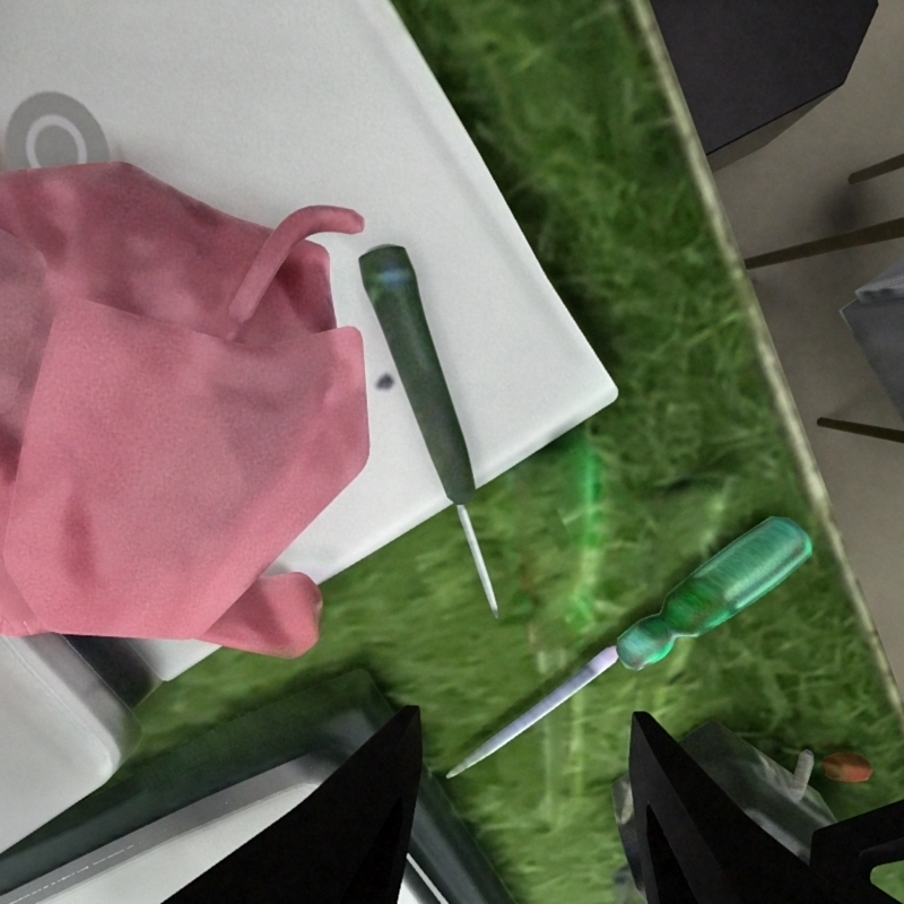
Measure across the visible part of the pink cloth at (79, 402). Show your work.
True size ≈ 13.6 cm
Edge pixels: (61, 633), (99, 162)
Apparent size = sqrt((99 - 61)^2 + (633 - 162)^2) = 473 px
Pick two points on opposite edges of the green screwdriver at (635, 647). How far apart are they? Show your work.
True size ≈ 16.0 cm
Edge pixels: (474, 763), (803, 528)
Apparent size = sqrt((803 - 474)^2 + (763 - 528)^2) = 404 px
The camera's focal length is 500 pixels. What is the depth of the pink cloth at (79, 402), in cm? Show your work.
Depth = focal length * true size / apparent size = 500 * 13.6 / 473 = 14.4 cm
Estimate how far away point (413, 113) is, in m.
0.156
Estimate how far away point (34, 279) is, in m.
0.133
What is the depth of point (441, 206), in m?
0.162
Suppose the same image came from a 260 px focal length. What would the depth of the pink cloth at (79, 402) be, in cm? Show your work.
Depth = focal length * true size / apparent size = 260 * 13.6 / 473 = 7.5 cm
